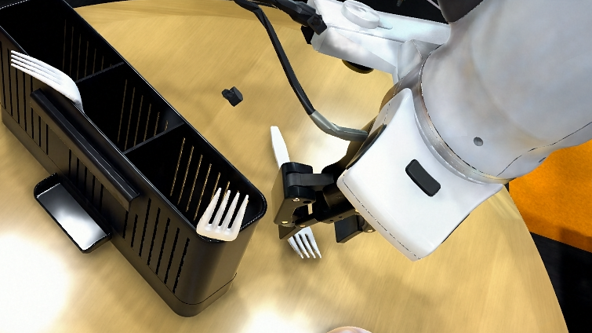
Has the white fork seen at (281, 151) got more than 0.84 meters of space between it and the camera? Answer yes or no. No
Tell me how far into the scene the plastic utensil seen at (224, 234) sits, measured from the camera. 0.407 meters
How far do you reckon the plastic utensil seen at (224, 234) is from the point at (36, 203)? 0.212 meters
Not the pixel distance, the real one: how far is the white fork seen at (281, 151) from the point at (175, 100)? 0.117 meters
Report the depth value at the point at (175, 100). 0.646 meters
Need to know the nearer one: the point at (202, 89) or the point at (368, 173). The point at (368, 173)
From the camera, how far is the point at (267, 260)? 0.560 meters
